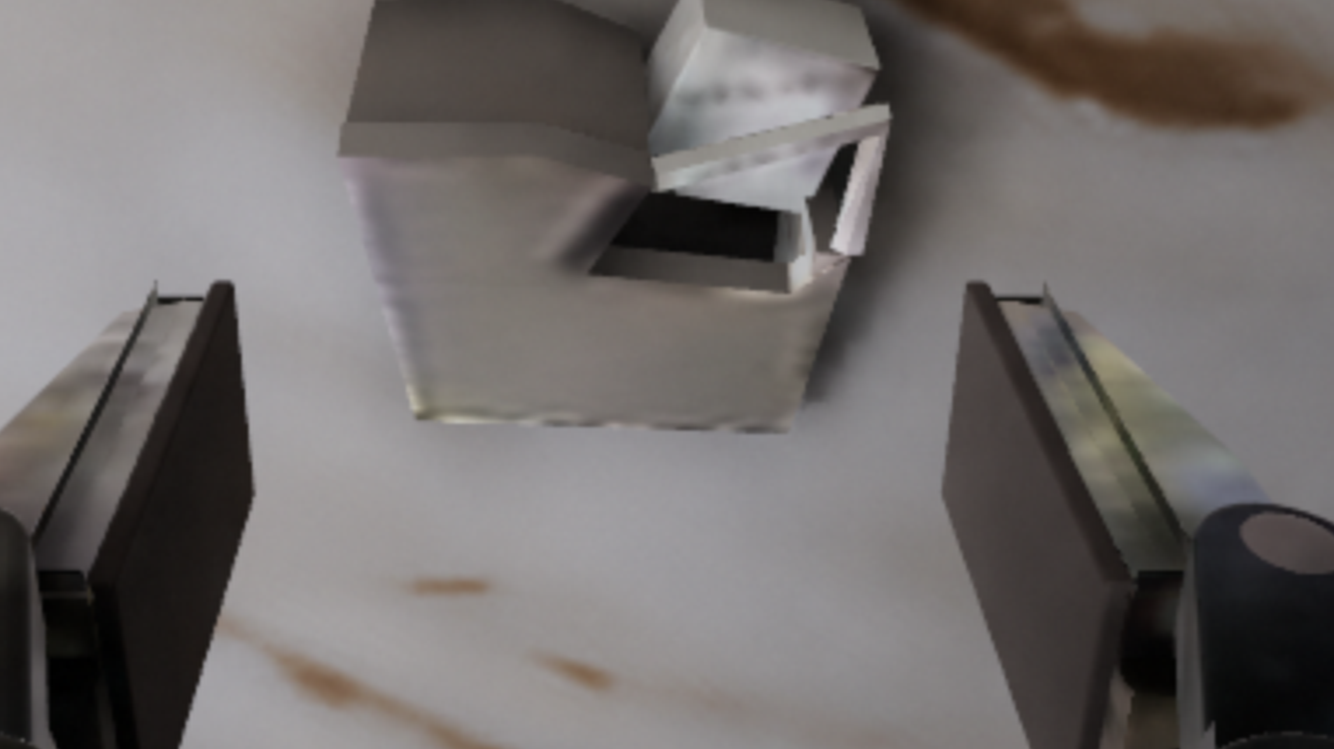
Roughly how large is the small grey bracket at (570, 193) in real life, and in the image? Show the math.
True span ≈ 5.0 cm
Edges: (347, 186), (871, 204)
Span in pixels = √((871 - 347)² + (204 - 186)²) = 524 px
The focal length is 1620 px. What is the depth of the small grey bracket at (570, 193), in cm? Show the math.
Distance from the camera = focal length · true span / span in pixels = 1620 · 5.0 / 524 = 15.5 cm
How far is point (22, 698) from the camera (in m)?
0.074
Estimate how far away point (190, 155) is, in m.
0.183
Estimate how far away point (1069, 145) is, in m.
0.183
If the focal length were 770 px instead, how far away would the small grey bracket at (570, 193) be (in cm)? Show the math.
Distance from the camera = focal length · true span / span in pixels = 770 · 5.0 / 524 = 7.3 cm
